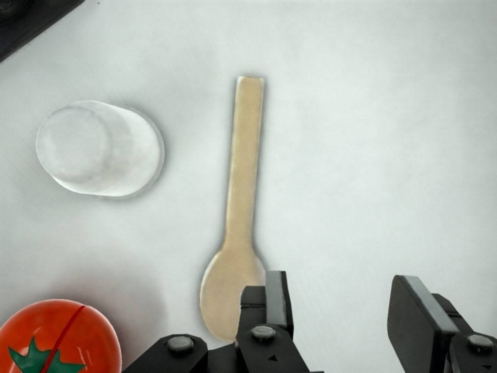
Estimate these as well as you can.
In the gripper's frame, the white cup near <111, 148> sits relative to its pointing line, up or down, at 41 mm up.
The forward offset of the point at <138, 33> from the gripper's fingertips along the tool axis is 124 mm.
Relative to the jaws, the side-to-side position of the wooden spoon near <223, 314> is 39 mm to the left.
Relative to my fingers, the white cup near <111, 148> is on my left.
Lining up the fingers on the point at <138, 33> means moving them 81 mm to the left and 84 mm up.
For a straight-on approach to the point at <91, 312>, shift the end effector 96 mm to the left and 37 mm down.
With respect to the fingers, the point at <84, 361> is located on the left.
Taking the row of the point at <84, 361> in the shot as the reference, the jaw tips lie above it.
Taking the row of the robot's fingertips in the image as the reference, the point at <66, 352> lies below it.
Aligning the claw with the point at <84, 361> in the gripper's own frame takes 96 mm to the left and 51 mm down.
